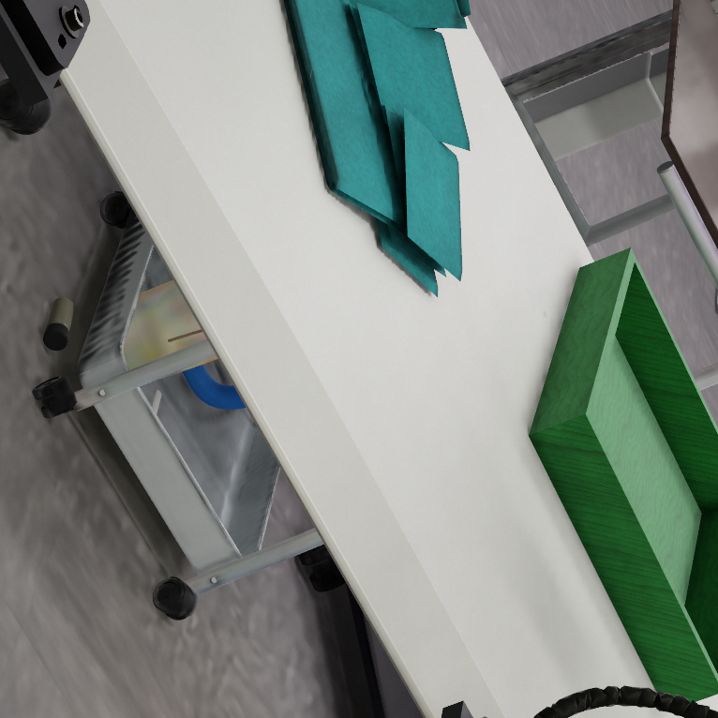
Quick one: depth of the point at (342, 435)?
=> ~1.94 meters
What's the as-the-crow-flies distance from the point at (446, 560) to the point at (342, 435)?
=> ~0.12 meters
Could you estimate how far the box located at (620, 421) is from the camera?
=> ~2.45 meters
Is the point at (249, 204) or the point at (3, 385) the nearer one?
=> the point at (249, 204)
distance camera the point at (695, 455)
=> ~2.54 meters
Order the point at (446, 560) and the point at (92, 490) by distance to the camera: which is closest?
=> the point at (446, 560)
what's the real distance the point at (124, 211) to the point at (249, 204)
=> ~1.96 meters
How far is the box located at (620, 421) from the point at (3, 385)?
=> ~1.17 meters
